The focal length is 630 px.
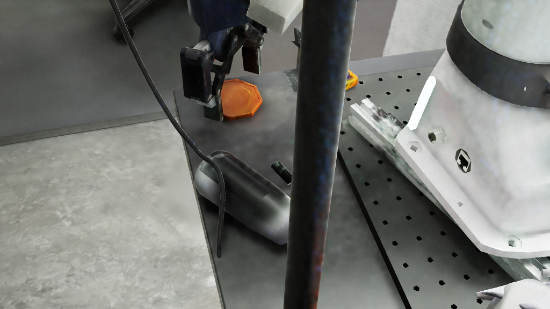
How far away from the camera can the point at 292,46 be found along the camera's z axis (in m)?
2.20

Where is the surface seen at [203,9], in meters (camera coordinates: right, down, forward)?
(-0.070, -0.142, 0.616)

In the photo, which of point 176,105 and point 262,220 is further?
point 176,105

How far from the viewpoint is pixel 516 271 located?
22.91 inches

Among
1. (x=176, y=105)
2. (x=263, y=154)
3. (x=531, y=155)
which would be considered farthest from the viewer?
(x=176, y=105)

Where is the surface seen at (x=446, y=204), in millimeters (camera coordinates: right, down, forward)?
(161, 47, 589)

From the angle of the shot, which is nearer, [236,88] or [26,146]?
[236,88]

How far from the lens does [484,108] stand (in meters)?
0.55

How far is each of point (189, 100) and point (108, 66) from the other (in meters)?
1.43

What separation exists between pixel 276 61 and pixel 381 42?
395 millimetres

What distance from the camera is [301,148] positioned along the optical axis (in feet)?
1.07

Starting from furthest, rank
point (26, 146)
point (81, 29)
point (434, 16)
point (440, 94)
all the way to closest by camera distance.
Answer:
point (81, 29), point (26, 146), point (434, 16), point (440, 94)

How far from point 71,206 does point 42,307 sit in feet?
0.99

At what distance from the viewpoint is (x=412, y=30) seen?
4.431 ft

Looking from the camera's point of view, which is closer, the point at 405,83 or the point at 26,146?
the point at 405,83

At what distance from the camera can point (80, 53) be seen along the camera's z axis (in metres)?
2.12

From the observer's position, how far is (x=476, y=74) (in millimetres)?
547

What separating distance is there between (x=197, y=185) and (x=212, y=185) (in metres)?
0.02

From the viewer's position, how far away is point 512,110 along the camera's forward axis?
0.54m

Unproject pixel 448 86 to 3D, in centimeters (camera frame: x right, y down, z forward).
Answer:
(15.9, -6.3, 57.9)

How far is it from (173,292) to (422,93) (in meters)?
1.07

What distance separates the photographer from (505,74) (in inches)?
20.86

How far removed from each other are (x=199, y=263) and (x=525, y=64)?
1189 millimetres
